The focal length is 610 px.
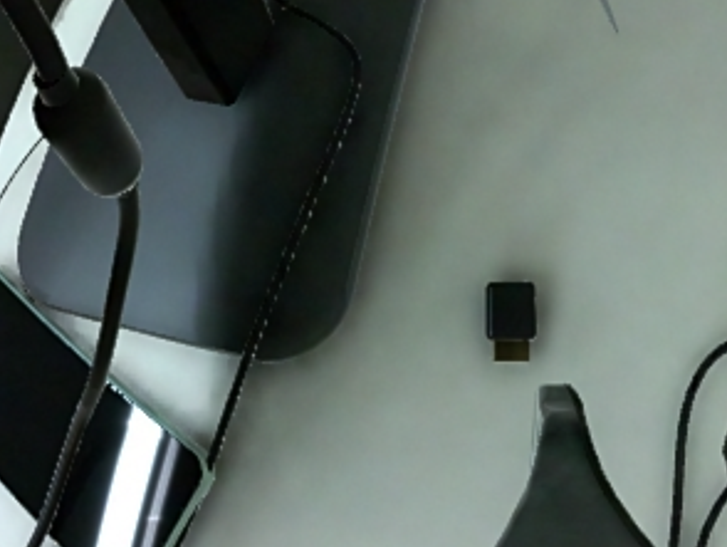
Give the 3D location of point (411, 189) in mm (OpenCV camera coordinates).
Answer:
(18, -31, 221)

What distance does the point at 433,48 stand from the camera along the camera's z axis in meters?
0.23

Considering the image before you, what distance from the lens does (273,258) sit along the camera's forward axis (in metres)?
0.21

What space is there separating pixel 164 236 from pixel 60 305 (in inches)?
2.29

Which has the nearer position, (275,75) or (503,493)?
(503,493)

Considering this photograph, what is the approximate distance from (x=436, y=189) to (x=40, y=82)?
153mm

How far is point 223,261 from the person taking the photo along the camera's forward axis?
0.706 ft

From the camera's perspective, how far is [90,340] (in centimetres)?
23.5

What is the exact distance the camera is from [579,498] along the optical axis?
6.9cm

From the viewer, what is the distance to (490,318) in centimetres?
19.4

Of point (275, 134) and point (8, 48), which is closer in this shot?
point (8, 48)

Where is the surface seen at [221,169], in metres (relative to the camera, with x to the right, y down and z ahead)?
(-0.054, -0.039, 0.224)

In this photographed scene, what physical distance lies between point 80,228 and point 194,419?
0.09 metres

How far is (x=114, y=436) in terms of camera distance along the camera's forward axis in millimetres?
212

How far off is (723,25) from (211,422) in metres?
0.26

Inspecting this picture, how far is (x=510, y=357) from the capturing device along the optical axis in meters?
0.19

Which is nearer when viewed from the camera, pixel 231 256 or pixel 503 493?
pixel 503 493
